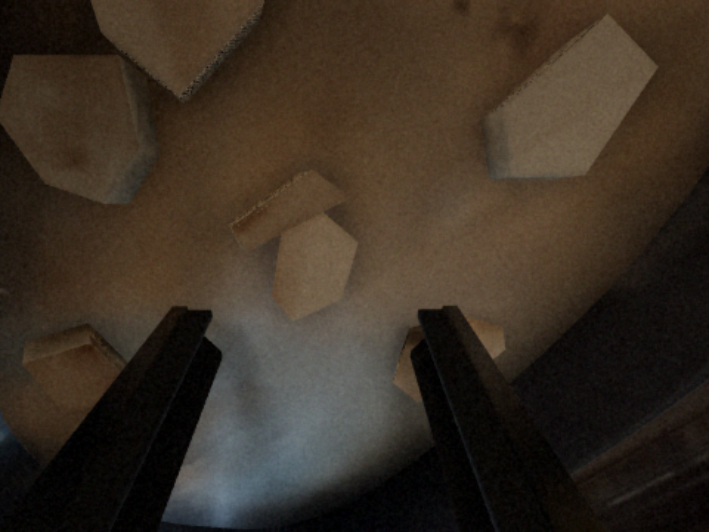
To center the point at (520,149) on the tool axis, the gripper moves 2.3 in to the right and 2.1 in up.
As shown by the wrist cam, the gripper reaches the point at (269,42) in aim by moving up.
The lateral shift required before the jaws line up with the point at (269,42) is 0.4 in to the left.
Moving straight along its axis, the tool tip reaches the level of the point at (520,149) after 0.4 in.
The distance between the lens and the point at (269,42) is 3.3 in.
